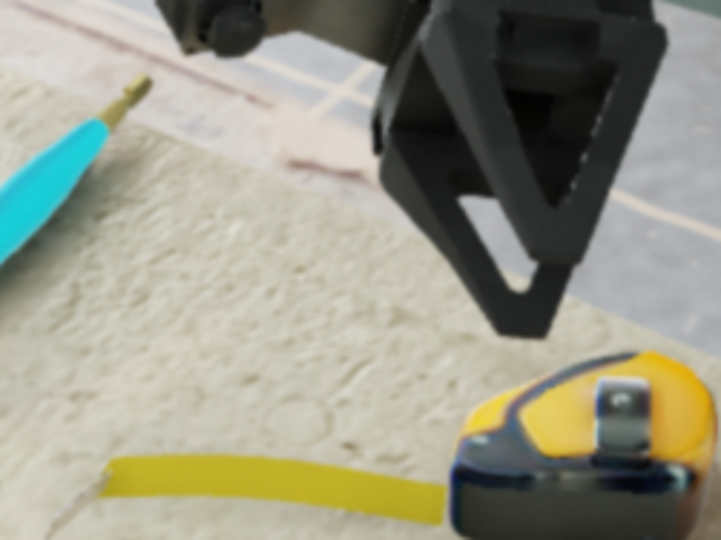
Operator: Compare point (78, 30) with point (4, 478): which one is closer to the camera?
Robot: point (4, 478)
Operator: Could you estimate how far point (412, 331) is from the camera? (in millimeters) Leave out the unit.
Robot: 902
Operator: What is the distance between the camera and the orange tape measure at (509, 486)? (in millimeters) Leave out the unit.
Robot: 799
